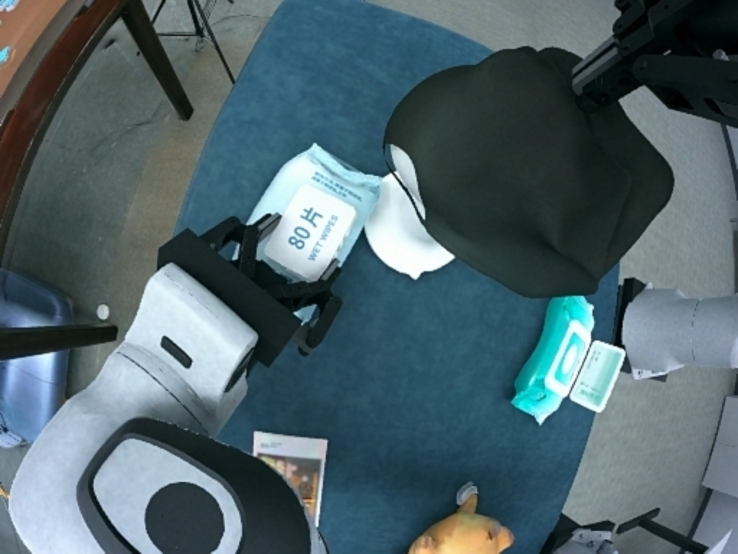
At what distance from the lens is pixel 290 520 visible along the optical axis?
106 mm

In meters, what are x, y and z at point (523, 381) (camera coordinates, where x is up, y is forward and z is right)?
(-0.144, 0.414, 0.213)

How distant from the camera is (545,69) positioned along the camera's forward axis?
15.5 centimetres

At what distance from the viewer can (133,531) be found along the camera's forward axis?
0.252ft

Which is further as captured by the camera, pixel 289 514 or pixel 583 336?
pixel 583 336

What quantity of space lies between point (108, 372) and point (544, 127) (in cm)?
27.3

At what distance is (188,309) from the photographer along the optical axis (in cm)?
14.4

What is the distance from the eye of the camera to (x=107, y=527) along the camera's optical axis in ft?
0.240

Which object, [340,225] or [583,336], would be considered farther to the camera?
[583,336]

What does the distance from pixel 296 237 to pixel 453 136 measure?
21.2 cm

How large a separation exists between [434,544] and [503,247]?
1.281ft

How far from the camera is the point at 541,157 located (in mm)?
146

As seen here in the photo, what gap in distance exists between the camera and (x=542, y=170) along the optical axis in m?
0.147

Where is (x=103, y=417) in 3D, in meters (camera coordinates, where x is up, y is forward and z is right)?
(-0.072, 0.123, -0.136)

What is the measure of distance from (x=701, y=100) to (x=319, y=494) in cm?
49.6

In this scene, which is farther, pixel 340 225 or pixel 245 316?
pixel 340 225

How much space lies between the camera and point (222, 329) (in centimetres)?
14.8
